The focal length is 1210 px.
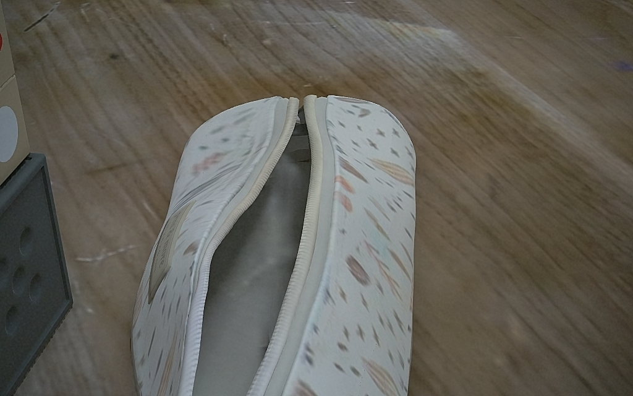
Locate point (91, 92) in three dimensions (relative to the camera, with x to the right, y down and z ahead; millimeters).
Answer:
(-95, -44, 509)

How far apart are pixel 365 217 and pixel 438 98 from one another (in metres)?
0.155

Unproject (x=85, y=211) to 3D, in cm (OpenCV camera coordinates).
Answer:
(-8.1, 0.5, 42.5)

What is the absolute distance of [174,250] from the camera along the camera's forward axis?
0.341 meters

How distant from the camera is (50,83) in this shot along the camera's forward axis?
52.0 centimetres

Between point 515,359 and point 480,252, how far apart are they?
5.6 cm

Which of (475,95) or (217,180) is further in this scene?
(475,95)

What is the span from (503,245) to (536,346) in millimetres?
53

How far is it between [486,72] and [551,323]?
6.92 inches

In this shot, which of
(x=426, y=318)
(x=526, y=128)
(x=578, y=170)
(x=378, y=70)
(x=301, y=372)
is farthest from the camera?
(x=378, y=70)

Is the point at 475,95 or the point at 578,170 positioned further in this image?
the point at 475,95

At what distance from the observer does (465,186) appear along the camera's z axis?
1.398 ft

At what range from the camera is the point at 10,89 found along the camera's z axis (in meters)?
0.335

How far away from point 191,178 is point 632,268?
5.81 inches

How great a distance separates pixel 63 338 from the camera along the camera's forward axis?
362 millimetres

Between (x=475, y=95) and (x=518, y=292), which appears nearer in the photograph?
(x=518, y=292)

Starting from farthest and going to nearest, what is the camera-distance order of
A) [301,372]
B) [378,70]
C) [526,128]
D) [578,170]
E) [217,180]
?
1. [378,70]
2. [526,128]
3. [578,170]
4. [217,180]
5. [301,372]

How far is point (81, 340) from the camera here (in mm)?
360

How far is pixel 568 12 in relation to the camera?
557mm

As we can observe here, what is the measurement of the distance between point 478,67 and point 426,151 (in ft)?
0.253

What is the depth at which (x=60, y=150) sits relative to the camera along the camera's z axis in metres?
0.466

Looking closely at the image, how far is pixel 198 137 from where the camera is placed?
42.5 cm

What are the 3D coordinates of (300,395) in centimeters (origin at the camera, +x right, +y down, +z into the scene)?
(-0.4, 4.5, 27.6)
